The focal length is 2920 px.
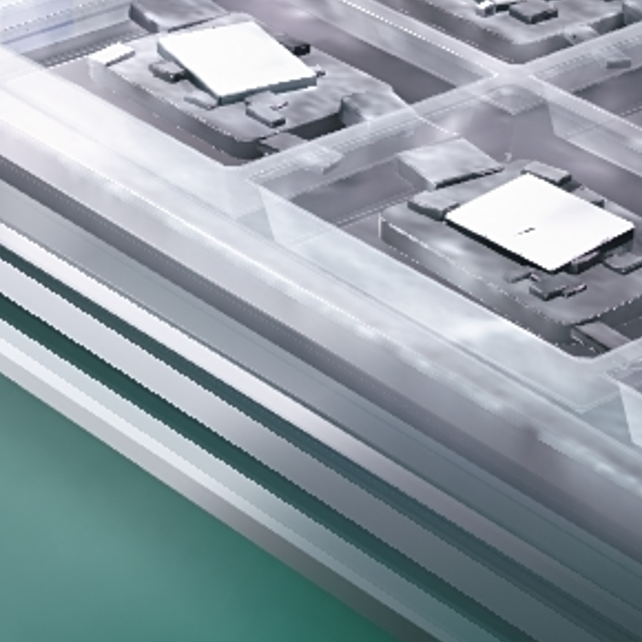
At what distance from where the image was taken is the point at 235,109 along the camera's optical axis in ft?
1.38

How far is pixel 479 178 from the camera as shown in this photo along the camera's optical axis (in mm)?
402

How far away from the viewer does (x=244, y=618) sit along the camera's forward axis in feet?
1.22

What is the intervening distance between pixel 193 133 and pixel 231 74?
0.01 m

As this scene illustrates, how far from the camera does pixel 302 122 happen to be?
41.6cm

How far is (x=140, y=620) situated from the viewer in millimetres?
371

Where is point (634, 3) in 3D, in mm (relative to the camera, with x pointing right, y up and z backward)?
(48, 49, -449)

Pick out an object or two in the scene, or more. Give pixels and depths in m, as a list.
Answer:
- electronic component (266,107): 0.418 m

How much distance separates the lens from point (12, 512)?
39.2 centimetres

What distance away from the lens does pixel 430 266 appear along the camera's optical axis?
1.265ft

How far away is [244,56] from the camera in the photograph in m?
0.43

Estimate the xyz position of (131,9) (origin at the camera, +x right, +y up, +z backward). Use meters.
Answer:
(-0.029, 0.048, -0.448)
